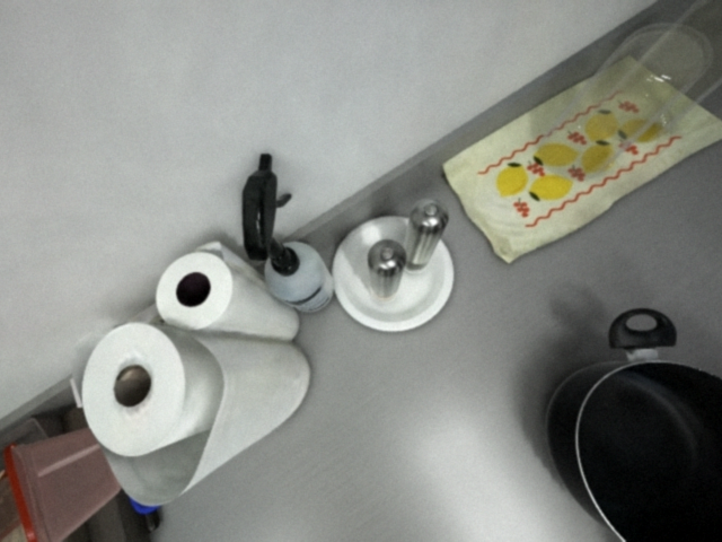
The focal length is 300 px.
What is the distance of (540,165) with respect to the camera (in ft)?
2.091

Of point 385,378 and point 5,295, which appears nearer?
point 5,295

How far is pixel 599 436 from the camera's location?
0.498m

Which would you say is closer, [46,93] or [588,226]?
[46,93]

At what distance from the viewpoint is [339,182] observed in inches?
18.70

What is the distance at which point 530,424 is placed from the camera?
50.8cm

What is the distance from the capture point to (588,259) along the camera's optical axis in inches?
22.88

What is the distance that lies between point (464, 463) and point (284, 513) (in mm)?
308

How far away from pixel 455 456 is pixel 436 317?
0.745 ft

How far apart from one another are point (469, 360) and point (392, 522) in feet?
0.942

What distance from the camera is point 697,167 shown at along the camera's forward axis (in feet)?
2.037

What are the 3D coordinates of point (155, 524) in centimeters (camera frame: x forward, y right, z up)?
(47.3, -35.1, -42.9)

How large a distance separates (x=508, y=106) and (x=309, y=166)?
411 millimetres

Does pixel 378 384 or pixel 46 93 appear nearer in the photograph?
pixel 46 93

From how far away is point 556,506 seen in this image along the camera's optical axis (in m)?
0.476

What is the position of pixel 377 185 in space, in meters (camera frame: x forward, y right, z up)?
(0.535, 0.025, 0.153)

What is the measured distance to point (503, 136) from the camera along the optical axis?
640 millimetres
